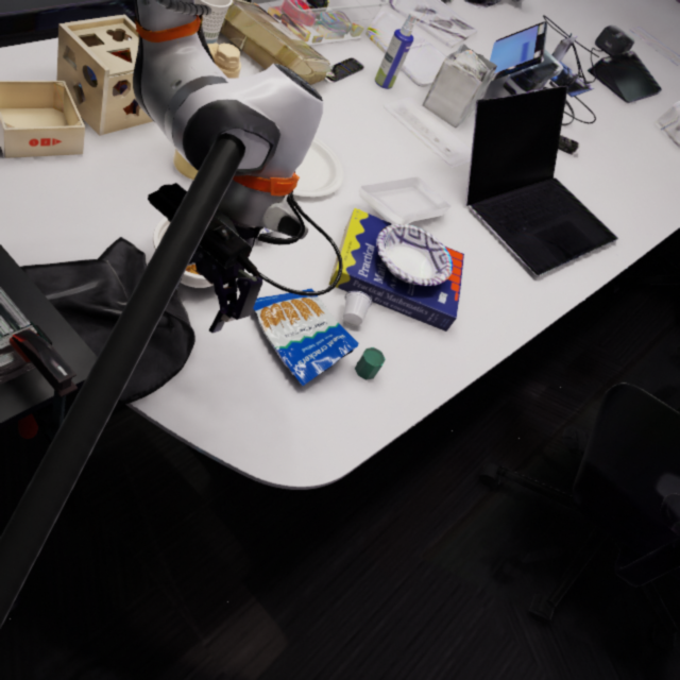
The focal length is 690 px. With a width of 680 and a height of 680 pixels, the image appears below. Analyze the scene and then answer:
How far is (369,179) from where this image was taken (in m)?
1.50

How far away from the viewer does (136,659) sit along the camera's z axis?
4.766ft

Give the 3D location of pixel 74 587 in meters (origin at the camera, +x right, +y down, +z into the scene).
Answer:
(-0.578, 0.539, 1.496)

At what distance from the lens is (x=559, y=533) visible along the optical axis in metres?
2.03

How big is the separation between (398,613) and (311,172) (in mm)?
1088

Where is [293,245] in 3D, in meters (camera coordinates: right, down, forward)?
(-0.087, -0.177, 1.290)

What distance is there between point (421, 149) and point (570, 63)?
963 mm

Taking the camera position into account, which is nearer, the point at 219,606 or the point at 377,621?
the point at 219,606

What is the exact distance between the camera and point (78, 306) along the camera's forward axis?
3.404ft

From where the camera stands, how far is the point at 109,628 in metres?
1.47

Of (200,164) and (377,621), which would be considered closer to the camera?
(200,164)

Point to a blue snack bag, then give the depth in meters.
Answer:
(296,330), 1.134 meters

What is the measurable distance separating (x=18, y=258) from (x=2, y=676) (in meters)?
0.86

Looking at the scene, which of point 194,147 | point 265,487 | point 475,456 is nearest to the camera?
point 194,147

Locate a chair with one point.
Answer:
[611,466]

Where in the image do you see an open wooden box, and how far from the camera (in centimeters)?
(41,124), 124.9 centimeters

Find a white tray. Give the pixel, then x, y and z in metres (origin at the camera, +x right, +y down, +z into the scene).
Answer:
[390, 203], at (0.104, -0.281, 1.415)

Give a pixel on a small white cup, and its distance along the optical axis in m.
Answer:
(355,301), 1.197 m

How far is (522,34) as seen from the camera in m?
1.90

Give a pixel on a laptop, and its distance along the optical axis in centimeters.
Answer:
[528,120], 159.3 centimeters

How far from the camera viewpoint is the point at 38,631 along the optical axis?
1422mm

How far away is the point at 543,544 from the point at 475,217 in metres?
1.01

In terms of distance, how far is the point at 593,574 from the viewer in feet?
6.50
